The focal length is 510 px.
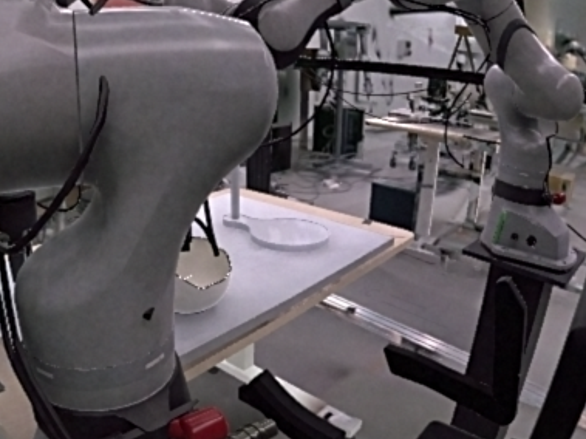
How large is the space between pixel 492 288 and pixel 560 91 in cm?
44.7

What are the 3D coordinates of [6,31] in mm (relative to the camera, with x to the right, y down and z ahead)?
(-145, -102, 225)

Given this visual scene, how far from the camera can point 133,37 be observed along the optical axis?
25.3 centimetres

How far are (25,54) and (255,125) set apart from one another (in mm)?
136

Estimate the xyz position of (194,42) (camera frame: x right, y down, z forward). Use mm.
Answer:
(-52, -98, 267)

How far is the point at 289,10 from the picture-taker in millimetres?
581

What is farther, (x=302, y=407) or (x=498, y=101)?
(x=498, y=101)

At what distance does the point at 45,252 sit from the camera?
297mm

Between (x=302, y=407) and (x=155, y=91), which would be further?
(x=302, y=407)

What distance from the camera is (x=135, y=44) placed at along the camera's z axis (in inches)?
9.95

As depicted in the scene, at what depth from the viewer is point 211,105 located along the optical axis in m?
0.274

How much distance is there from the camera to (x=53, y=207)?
0.785 feet

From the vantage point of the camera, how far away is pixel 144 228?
0.276 m

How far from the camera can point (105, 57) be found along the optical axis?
24.5cm

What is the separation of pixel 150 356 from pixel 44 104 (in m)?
0.171

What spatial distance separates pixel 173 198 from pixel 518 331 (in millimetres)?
818

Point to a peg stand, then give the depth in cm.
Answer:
(266, 238), 104.3 cm

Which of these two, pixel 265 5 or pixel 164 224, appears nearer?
pixel 164 224
